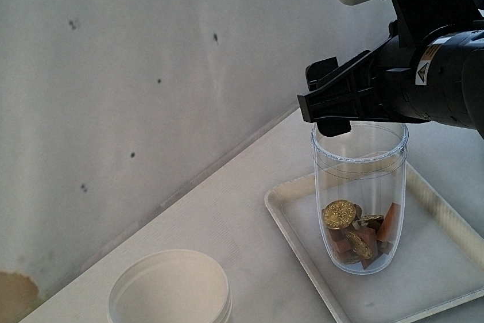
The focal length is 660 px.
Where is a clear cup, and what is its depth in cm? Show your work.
Pixel: (355, 205)
Edge pixels: (317, 210), (404, 208)
Apparent span = √((404 - 317)² + (210 - 208)²) = 87 px
Physical span ≈ 8.1 cm
Distance = focal length · physical span / apparent span = 660 · 8.1 / 87 = 61.4 cm
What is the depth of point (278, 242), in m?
0.743
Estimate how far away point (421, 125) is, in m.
0.859
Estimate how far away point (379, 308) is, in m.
0.643
